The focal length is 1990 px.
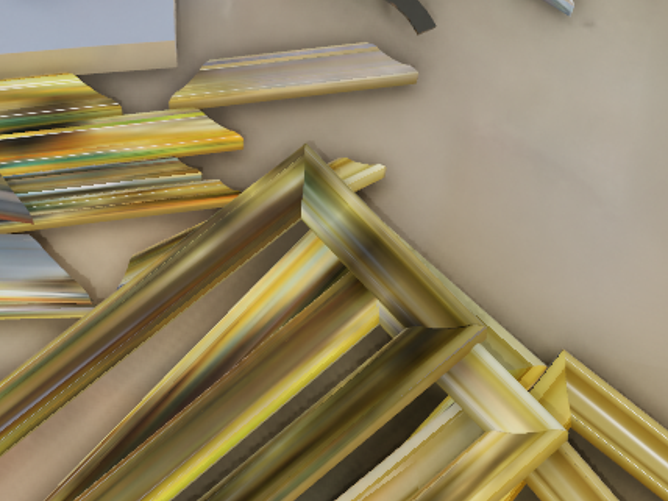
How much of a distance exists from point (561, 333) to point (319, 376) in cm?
10.6

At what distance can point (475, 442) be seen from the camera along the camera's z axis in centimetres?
80.7

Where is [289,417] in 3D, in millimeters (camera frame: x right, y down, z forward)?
(-19, 70, 839)

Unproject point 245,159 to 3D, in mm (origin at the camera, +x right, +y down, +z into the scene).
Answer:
(-39, -40, 872)

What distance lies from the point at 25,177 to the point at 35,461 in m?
0.122

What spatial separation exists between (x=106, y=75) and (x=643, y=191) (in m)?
0.243

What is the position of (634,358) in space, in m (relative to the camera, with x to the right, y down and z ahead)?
(0.129, 0.046, 0.852)

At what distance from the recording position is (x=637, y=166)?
87.8 centimetres

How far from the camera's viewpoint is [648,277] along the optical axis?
86.3 centimetres

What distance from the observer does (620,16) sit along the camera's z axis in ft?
2.951

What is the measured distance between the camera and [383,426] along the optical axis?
83.9cm

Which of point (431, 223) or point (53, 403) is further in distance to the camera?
point (431, 223)

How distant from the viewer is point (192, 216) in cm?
86.4

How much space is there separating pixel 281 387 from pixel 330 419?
0.029m

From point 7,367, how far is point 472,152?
0.222 m

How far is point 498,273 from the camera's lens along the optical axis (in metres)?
0.861

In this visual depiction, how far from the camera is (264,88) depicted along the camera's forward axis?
0.867 m

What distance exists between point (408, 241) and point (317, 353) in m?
0.072

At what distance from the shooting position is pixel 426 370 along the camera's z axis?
80.1 centimetres
